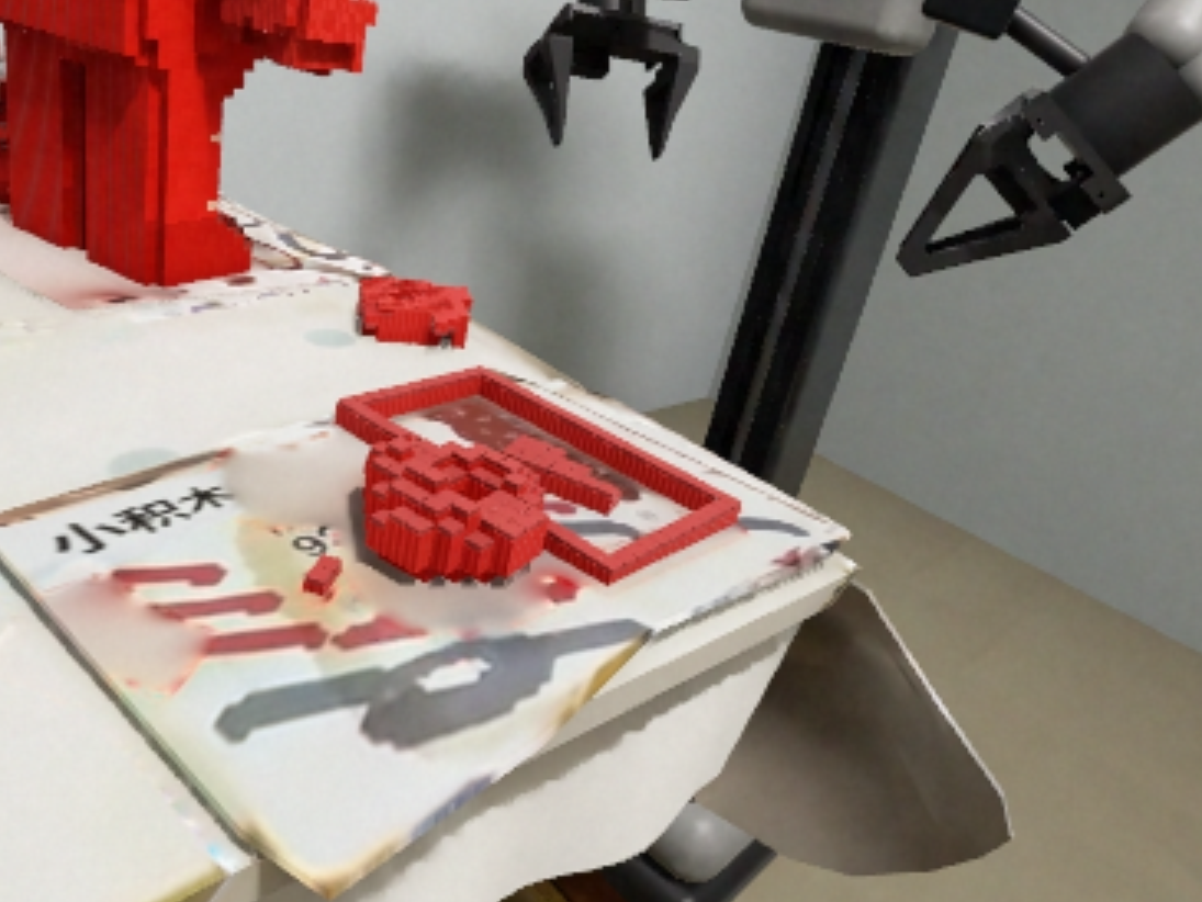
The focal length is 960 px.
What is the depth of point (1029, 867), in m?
1.229
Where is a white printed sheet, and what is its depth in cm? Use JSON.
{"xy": [205, 548], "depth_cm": 31.0}
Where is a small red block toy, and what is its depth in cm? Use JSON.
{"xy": [554, 475], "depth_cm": 37.9}
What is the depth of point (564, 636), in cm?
29.5
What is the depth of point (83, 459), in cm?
35.7
